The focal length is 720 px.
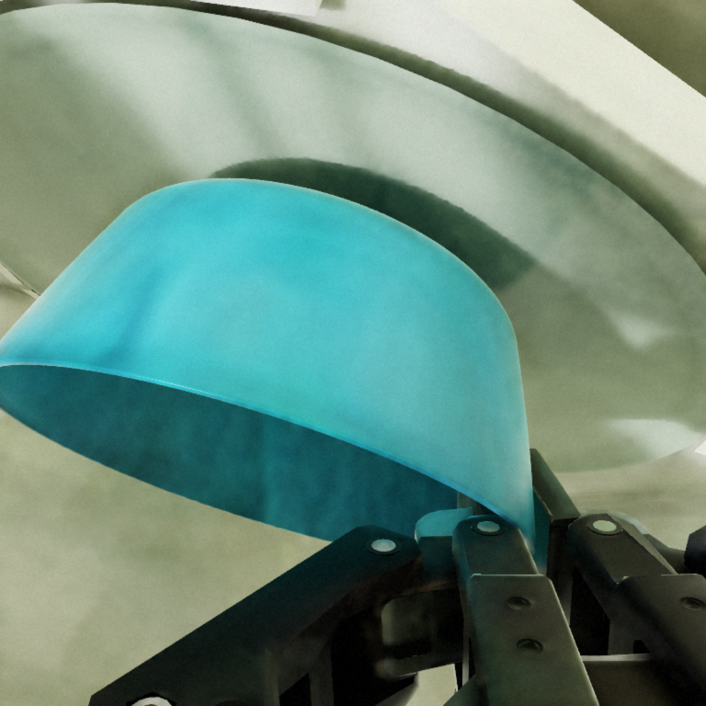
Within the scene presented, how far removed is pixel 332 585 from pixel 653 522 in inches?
8.29

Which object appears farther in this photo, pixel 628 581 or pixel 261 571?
pixel 261 571

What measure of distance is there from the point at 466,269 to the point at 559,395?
91mm

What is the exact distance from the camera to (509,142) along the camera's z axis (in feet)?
0.397

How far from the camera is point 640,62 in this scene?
12.4 cm

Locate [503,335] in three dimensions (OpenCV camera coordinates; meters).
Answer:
(0.029, -0.003, 0.140)

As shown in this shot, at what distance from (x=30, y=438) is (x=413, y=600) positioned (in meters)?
0.224

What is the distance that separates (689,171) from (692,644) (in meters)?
0.077

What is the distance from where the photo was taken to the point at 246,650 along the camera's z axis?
0.092m

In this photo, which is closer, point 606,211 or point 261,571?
point 606,211

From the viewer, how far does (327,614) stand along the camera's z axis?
0.102 meters

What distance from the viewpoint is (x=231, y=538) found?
31.4 cm

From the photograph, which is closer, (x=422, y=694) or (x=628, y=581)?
(x=628, y=581)

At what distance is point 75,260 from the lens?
137 millimetres

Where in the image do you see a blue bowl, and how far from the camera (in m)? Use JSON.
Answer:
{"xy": [210, 288], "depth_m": 0.113}

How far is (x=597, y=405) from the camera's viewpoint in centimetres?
21.1

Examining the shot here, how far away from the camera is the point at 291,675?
9.6 cm

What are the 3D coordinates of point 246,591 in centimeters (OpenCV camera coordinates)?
(-4.6, 10.3, 31.2)
